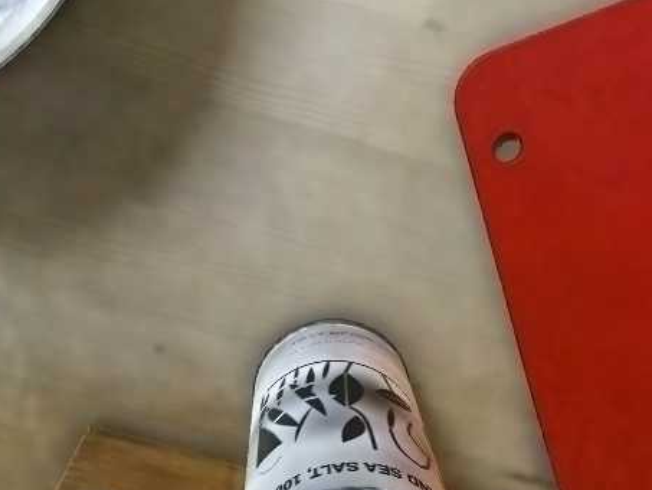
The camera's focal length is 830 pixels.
* **camera-to-spot at pixel x=180, y=67 distance:** 9.4 inches.
* **sensor-to-spot at pixel x=432, y=39 distance:** 9.4 inches.
* **the spot at pixel x=29, y=77 distance from lens:** 9.3 inches.
* **depth to the spot at pixel x=510, y=248:** 9.9 inches.
* **measured depth of the spot at pixel x=261, y=299:** 10.0 inches.
